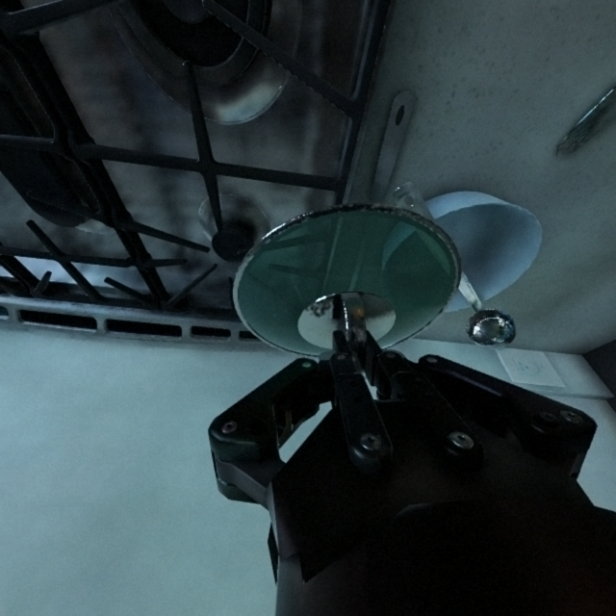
Operator: How far off is the steel ladle located at x=493, y=322 from the hand's fingertips?
Robot: Roughly 0.311 m.
